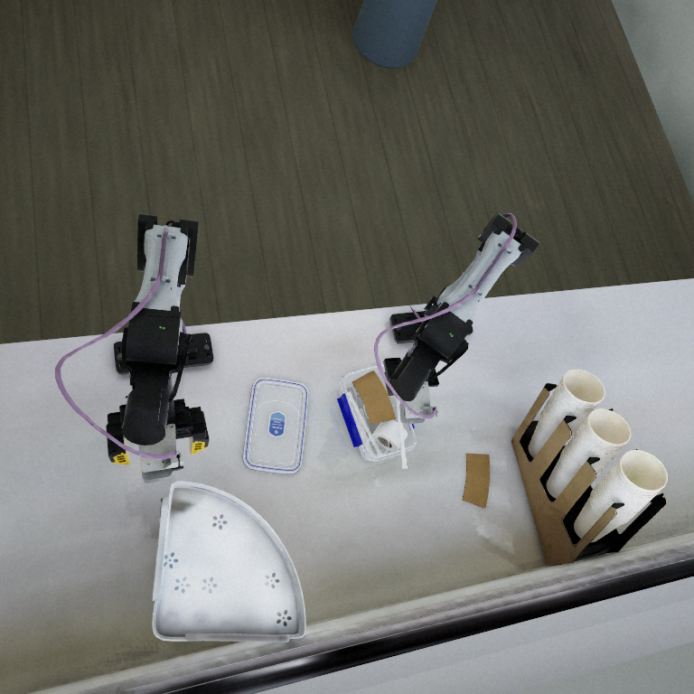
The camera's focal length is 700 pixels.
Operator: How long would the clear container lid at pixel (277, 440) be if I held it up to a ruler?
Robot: about 0.20m
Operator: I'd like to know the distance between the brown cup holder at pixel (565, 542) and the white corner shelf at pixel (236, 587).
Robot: about 0.72m
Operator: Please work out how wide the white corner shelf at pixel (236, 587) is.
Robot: about 0.21m
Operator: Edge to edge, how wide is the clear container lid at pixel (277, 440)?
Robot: about 0.13m
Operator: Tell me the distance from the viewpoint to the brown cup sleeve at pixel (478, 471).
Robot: about 1.57m
